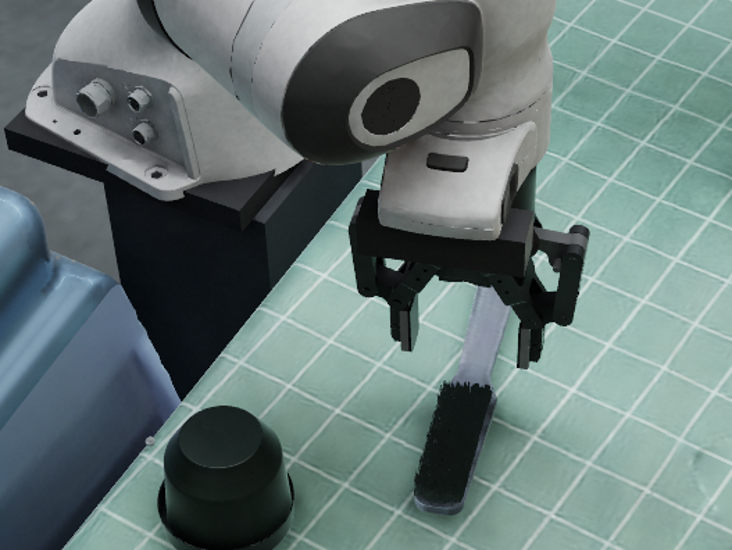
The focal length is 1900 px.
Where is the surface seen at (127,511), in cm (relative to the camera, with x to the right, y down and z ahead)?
(-14.6, 14.4, 115.2)

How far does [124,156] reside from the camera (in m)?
1.358

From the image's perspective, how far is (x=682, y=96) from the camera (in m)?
1.421

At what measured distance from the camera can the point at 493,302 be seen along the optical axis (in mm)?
1259

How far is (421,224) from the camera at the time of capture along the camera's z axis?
97.5 centimetres

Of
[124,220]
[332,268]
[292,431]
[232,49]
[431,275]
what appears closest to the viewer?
[232,49]

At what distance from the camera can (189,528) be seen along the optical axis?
3.642ft

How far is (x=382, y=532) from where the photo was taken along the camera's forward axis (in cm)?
113.5

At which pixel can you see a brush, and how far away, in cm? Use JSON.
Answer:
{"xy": [439, 479], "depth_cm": 113.4}

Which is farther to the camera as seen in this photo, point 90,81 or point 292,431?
point 90,81

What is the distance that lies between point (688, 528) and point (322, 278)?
312 mm

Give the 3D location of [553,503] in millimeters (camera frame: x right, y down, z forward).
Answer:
(113, 138, 1147)

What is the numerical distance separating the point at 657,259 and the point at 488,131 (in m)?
0.347

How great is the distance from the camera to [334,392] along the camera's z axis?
1.217 m

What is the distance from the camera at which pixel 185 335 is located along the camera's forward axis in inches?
58.04

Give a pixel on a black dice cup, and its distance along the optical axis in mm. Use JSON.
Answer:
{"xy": [211, 482], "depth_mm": 1084}

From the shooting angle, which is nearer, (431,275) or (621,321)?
(431,275)

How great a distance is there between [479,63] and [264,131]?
1.364ft

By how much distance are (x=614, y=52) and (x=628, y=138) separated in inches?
4.03
